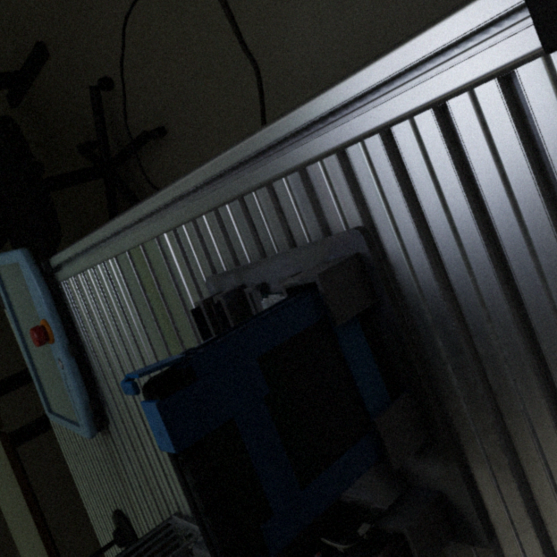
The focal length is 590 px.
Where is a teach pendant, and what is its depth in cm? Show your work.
Pixel: (47, 314)
Endpoints: (14, 249), (85, 438)
Size in pixels = √((85 − 14)² + (438 − 249)²) = 202 px
True size ≈ 29.8 cm
Distance from the camera = focal length × true size / size in pixels = 590 × 29.8 / 202 = 87.0 cm
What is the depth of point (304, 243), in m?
0.421
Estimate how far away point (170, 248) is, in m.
0.573
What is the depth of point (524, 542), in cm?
35.6
